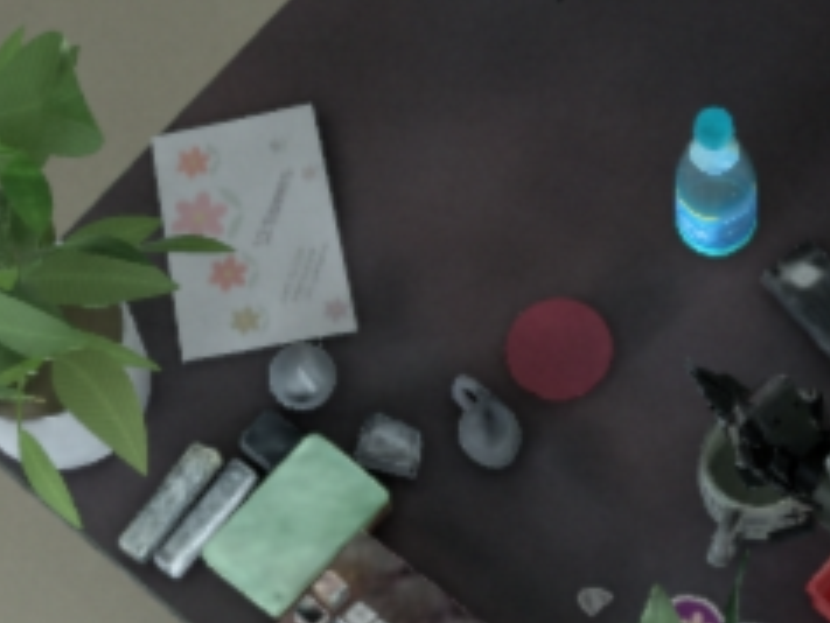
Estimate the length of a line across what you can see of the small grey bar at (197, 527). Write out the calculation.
True size ≈ 11.2 cm
Endpoints: (163, 570), (248, 465)
Size in pixels = √((248 - 163)² + (570 - 465)²) = 135 px
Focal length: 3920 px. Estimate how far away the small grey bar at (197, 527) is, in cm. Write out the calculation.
Distance from the camera = focal length × true size / size in pixels = 3920 × 11.2 / 135 = 325.2 cm
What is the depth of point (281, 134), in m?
3.399
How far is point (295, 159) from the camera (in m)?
3.390
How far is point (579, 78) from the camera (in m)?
3.426
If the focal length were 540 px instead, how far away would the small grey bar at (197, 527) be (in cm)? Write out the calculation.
Distance from the camera = focal length × true size / size in pixels = 540 × 11.2 / 135 = 44.8 cm
